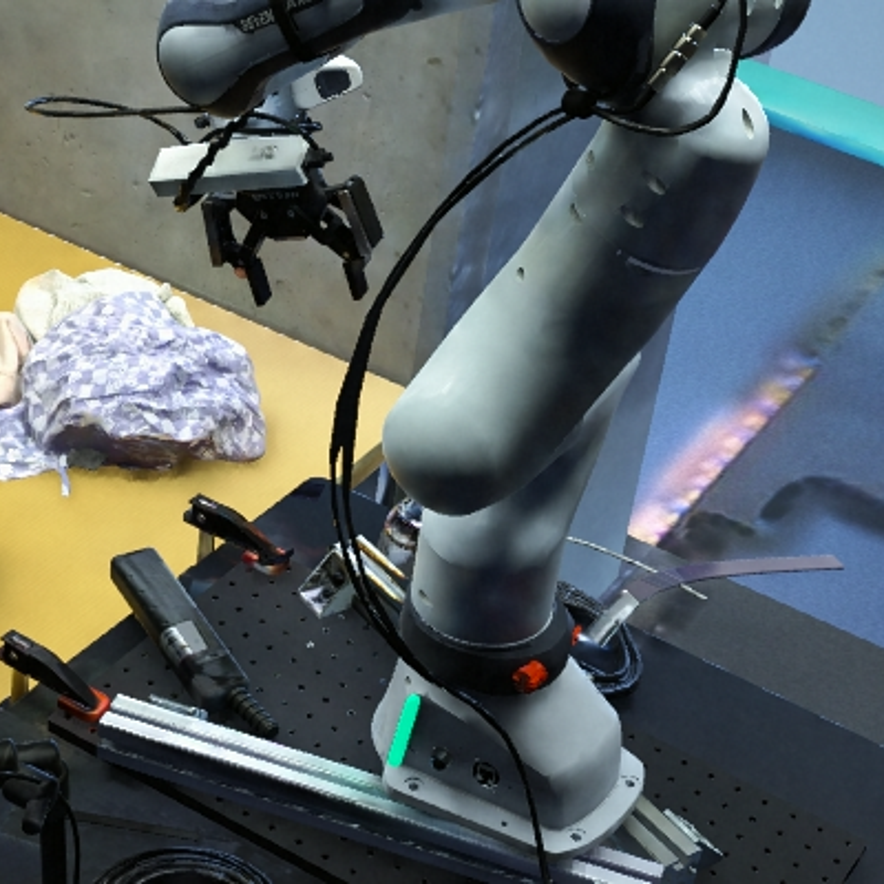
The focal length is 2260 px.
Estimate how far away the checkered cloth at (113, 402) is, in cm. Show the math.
Physical size ≈ 17.9 cm
Edge pixels: (94, 300), (126, 468)
Size in the image = √((126 − 94)² + (468 − 300)²) = 171 px
Distance from the camera = focal length × physical size / size in the image = 2260 × 17.9 / 171 = 236.6 cm
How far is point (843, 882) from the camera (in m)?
1.818
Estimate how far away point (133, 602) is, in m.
1.949
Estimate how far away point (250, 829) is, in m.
1.768
